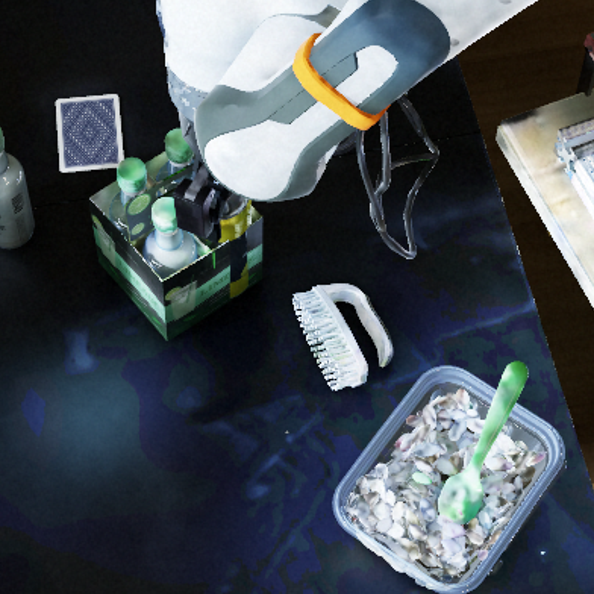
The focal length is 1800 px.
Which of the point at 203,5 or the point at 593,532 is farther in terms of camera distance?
the point at 593,532

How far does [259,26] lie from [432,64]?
21.3 cm

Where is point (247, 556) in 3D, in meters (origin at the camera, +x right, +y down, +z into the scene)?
(-0.043, 0.225, 1.563)

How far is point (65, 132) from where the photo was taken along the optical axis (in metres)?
1.775

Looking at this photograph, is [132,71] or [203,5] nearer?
[203,5]

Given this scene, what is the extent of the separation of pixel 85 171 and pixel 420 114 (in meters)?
0.337

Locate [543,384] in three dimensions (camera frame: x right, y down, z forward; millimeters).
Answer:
(224, 79, 1650)

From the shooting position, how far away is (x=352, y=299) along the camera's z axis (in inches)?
66.10

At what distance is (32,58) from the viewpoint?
1.822 m

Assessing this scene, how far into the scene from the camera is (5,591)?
5.065 ft

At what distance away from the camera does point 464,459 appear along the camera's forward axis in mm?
1574

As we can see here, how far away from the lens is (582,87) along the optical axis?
1750mm

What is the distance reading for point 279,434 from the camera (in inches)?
63.82

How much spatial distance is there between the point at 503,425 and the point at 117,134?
1.632 ft

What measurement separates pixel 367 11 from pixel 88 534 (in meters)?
0.636

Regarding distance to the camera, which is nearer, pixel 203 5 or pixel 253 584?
pixel 203 5

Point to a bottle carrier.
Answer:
(205,282)

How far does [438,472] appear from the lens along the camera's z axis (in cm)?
157.0
